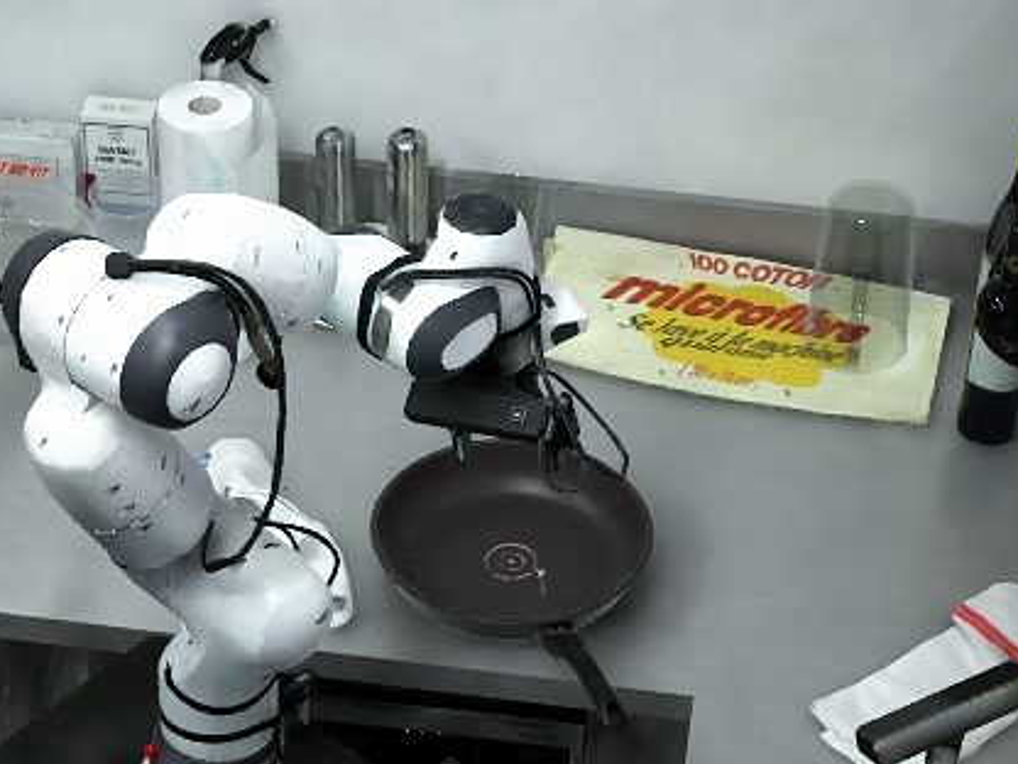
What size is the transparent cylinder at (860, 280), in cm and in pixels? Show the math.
Real size ≈ 23.6 cm
Opposite edges: (852, 374), (869, 178)
Size in pixels = √((869 − 852)² + (374 − 178)²) = 197 px
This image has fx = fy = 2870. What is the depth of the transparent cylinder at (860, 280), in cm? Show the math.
Depth = focal length × real size ÷ size in pixels = 2870 × 23.6 ÷ 197 = 343.8 cm
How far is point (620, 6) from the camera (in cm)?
347.2
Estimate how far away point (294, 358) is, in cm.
350.0
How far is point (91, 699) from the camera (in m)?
2.981
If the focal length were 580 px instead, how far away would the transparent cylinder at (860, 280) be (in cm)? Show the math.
Depth = focal length × real size ÷ size in pixels = 580 × 23.6 ÷ 197 = 69.5 cm
